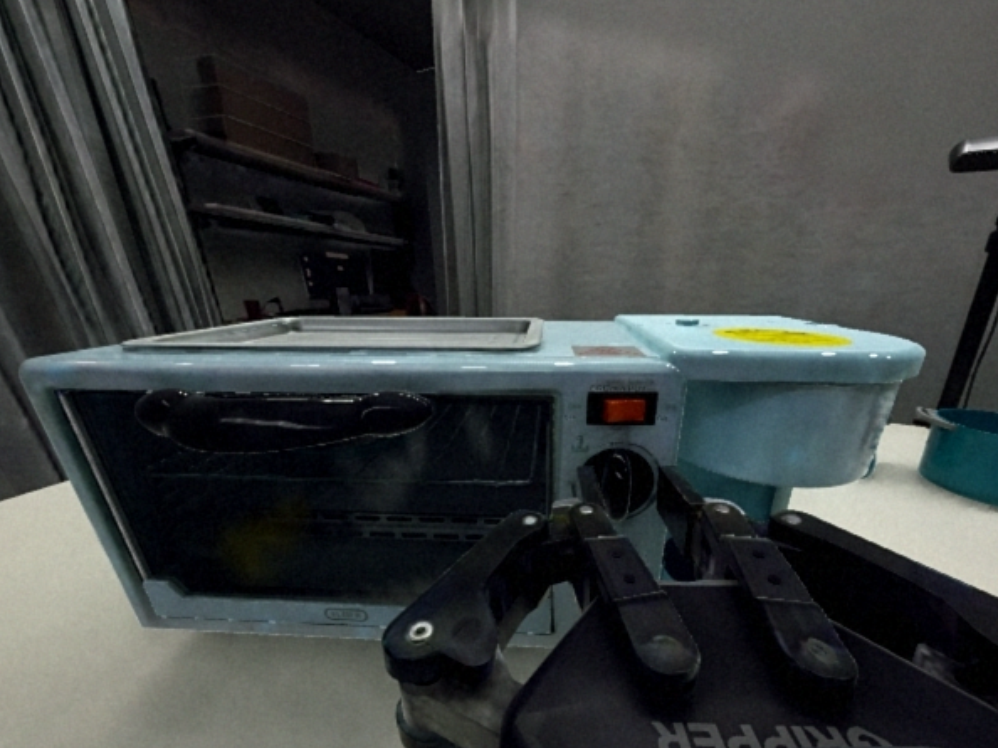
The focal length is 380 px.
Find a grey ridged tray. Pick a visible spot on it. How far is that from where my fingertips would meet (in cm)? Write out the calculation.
Where the fingertips would meet: pixel (626, 488), depth ≈ 16.7 cm
Grey ridged tray: pixel (503, 328), depth ≈ 31.9 cm
Forward = object depth - fingertip depth = 31.9 - 16.7 = 15.2 cm
Right of the fingertips ≈ -6.5 cm
Down from the fingertips ≈ -10.7 cm
Total distance = √(forward² + right² + down²) = √(15.2² + (-6.5)² + (-10.7)²) = 19.7 cm
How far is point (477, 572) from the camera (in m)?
0.09
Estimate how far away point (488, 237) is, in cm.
118.1
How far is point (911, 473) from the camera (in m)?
0.49
